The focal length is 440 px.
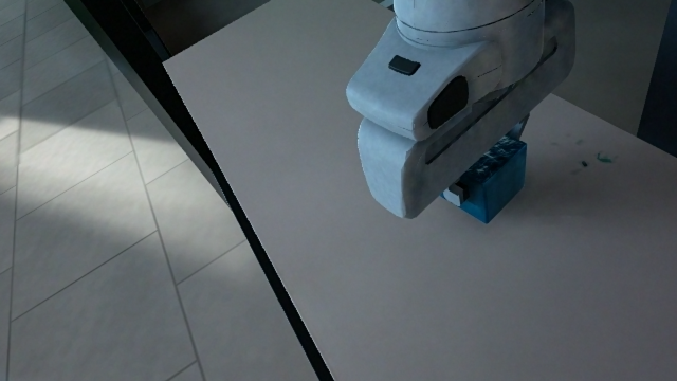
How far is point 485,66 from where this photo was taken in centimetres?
25.1

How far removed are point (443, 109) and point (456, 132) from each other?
5.4 centimetres

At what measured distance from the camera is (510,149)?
0.35 meters

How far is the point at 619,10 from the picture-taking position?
65.56 inches

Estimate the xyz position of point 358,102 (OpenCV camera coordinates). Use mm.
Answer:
(12, -55, 276)

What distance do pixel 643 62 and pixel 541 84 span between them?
1448 mm

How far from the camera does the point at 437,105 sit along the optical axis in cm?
24.8

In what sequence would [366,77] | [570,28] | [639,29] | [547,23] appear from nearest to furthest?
1. [366,77]
2. [547,23]
3. [570,28]
4. [639,29]

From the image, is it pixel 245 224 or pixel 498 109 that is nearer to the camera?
pixel 498 109

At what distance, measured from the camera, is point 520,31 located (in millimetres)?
246

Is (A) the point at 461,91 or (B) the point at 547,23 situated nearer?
(A) the point at 461,91

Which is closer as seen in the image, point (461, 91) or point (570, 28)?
point (461, 91)

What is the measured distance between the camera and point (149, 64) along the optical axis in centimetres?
115.9

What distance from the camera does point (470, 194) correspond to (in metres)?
0.37

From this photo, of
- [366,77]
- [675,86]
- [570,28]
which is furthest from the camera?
[675,86]

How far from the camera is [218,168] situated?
55.73 inches

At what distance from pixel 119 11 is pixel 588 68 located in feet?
4.79

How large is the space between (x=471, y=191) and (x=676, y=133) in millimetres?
497

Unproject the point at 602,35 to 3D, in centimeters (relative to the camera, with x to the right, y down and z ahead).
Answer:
(95.7, -56.2, 160.5)

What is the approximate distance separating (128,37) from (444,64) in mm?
1076

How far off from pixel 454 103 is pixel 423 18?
0.166ft

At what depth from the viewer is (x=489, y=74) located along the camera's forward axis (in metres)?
0.26

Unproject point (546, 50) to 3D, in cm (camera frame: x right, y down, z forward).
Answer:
(15.4, -10.4, 32.8)
